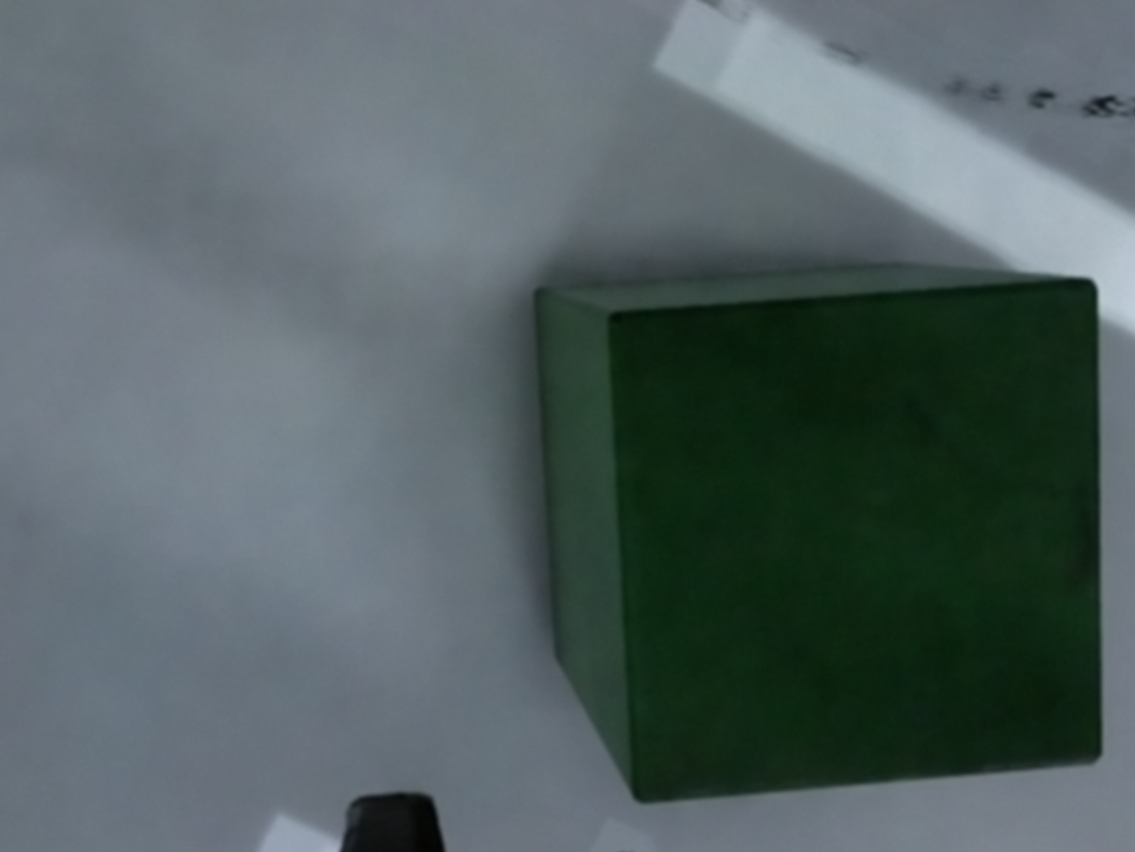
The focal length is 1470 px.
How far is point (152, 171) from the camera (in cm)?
18.7
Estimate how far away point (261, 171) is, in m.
0.188
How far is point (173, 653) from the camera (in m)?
0.196
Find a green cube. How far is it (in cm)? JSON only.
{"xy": [714, 473], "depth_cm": 14.5}
